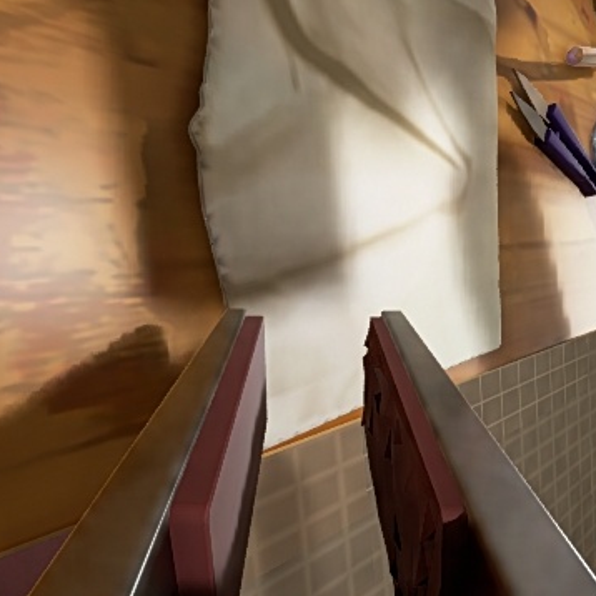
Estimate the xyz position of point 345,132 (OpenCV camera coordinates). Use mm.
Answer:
(15, -53, 141)

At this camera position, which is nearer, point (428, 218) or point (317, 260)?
point (317, 260)

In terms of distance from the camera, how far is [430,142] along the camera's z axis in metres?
0.166

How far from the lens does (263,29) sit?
12.4cm

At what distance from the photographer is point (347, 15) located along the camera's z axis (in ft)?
0.466

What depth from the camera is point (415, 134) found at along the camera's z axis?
0.161m

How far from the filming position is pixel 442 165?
0.170 meters

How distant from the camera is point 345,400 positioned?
0.455 feet

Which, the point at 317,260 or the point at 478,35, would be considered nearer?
the point at 317,260

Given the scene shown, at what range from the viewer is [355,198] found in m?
0.143

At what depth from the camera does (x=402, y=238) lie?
0.156m

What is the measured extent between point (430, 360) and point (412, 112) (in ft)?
0.437

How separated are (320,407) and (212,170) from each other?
0.076m

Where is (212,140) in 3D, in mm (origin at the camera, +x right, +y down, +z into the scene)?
(-22, -41, 114)

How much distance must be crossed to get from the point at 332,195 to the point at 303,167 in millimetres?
13

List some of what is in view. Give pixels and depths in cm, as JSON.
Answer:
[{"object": "purple thread snips", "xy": [566, 153], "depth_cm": 22.8}]

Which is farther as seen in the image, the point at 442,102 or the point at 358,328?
the point at 442,102

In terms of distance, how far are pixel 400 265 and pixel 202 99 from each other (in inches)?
3.31
